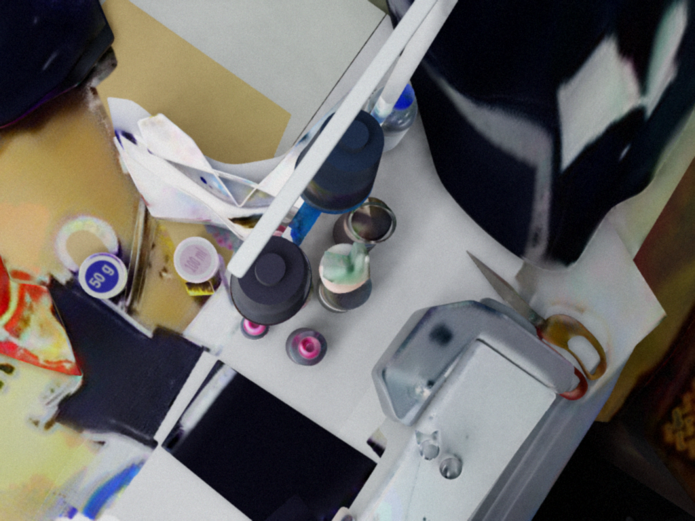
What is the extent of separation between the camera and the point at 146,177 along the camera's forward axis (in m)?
1.17

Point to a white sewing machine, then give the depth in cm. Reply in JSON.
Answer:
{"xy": [477, 372], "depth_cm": 101.3}

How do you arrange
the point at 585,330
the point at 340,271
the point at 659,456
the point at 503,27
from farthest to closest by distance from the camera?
the point at 659,456
the point at 585,330
the point at 503,27
the point at 340,271

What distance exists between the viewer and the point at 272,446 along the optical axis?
3.923 feet

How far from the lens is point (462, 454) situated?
100.3 centimetres

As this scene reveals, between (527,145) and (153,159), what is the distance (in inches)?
19.74

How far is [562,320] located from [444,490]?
359 millimetres

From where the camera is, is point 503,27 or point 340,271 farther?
point 503,27

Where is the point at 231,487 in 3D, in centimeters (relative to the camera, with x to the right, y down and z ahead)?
(-15.7, 30.6, 118.7)

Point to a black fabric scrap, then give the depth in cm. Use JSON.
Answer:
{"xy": [135, 374], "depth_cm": 118.8}

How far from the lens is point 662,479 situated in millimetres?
1585

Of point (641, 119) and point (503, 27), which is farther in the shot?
point (641, 119)

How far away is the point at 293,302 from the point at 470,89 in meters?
0.47

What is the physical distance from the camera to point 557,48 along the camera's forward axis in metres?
1.21

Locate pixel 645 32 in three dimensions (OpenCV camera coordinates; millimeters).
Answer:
(429, -328, 1267)

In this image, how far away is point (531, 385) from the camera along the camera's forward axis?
1018 mm

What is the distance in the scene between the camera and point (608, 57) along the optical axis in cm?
124.2

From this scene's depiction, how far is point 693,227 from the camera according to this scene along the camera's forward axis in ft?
5.17

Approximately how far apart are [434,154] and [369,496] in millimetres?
483
